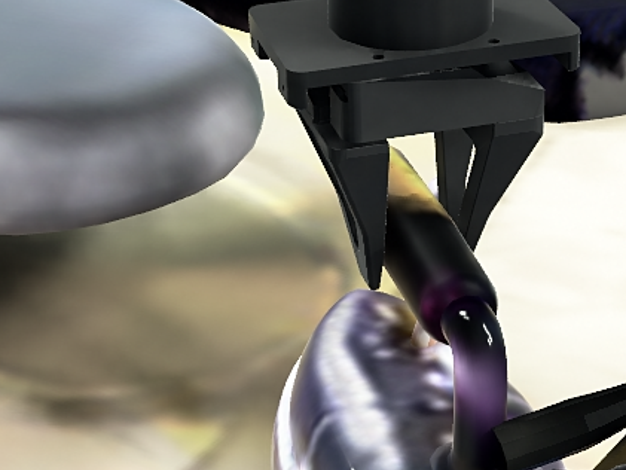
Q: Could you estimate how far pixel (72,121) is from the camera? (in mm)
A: 744 mm.
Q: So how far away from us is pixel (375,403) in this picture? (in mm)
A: 645 mm.
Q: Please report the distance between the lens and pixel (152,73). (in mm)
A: 778 mm.
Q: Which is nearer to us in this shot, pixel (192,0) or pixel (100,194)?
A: Pixel (100,194).
